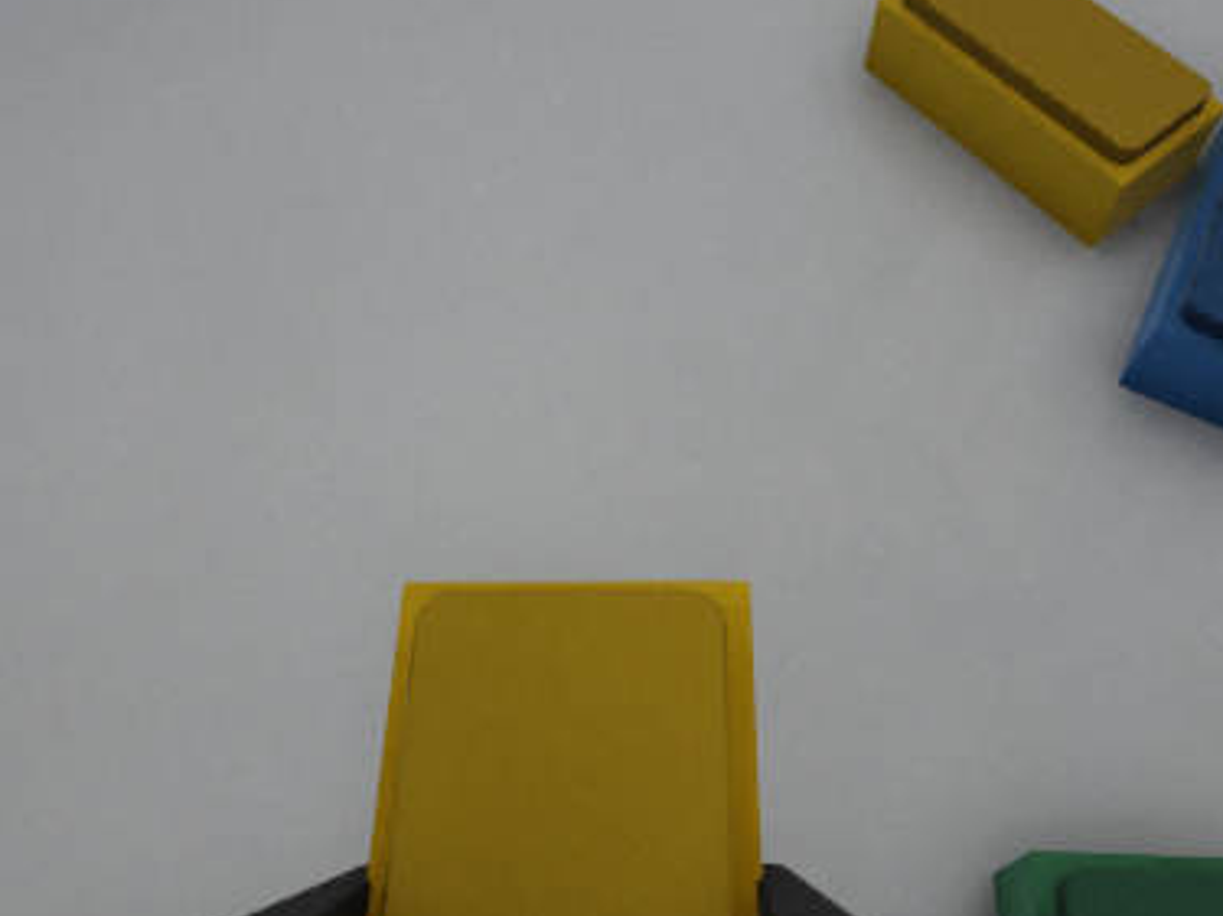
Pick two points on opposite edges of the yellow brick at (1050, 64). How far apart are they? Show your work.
Real span ≈ 3.7 cm
Opposite edges: (975, 159), (1098, 5)
Apparent span = √((1098 − 975)² + (159 − 5)²) = 197 px
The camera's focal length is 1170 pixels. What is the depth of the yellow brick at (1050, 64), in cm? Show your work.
Depth = focal length × real span / apparent span = 1170 × 3.7 / 197 = 22.0 cm
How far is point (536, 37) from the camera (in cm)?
25.6
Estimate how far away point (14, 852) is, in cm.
16.7
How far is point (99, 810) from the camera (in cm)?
17.0
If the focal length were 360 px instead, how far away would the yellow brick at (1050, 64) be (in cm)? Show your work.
Depth = focal length × real span / apparent span = 360 × 3.7 / 197 = 6.8 cm
